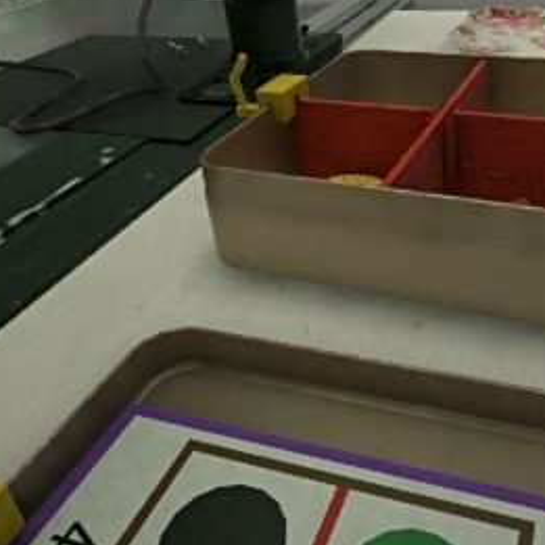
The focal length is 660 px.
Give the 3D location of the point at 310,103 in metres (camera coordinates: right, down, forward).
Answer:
(0.021, -0.093, 0.355)

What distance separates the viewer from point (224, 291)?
1.017 feet

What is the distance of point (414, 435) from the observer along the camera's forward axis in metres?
0.223

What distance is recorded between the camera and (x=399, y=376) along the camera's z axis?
229 mm

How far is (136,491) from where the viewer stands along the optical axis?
0.725 ft

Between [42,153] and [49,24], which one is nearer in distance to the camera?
[42,153]

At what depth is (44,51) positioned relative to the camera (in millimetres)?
724

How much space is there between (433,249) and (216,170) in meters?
0.101

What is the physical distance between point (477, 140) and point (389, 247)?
93 millimetres

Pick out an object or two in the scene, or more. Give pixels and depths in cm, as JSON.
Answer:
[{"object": "brown tin lid", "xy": [464, 418], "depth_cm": 22.4}, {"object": "hook", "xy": [280, 95], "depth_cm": 34.7}, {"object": "cookie tin box", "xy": [433, 266], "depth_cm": 26.3}]

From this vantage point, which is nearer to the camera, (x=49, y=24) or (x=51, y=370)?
(x=51, y=370)

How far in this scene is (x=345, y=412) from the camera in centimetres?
23.7

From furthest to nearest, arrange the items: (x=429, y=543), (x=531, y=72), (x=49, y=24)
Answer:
(x=49, y=24)
(x=531, y=72)
(x=429, y=543)

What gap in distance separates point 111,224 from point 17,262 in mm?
49

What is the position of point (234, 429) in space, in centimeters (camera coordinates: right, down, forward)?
(-1.1, 5.1, 23.4)

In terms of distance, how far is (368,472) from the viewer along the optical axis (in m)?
0.210

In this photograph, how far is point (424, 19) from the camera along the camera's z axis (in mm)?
678

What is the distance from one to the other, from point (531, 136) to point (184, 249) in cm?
18.2
